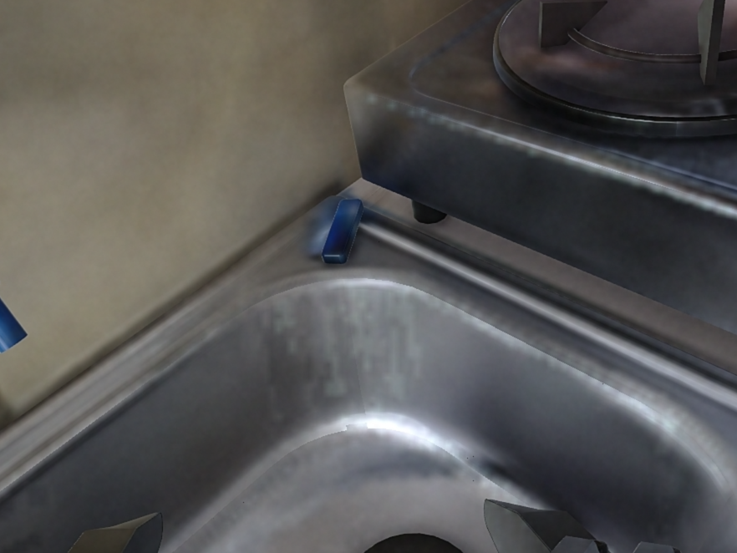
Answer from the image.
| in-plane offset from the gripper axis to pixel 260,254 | Left by 1.3 inches, up by 2.9 inches. |
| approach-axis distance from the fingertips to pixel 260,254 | 14.3 inches. |
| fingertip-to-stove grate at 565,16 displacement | Right by 5.9 inches, up by 8.4 inches, forward by 9.5 inches. |
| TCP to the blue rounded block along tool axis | 13.8 inches. |
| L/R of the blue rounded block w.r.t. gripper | Right. |
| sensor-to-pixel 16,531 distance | 19.2 inches. |
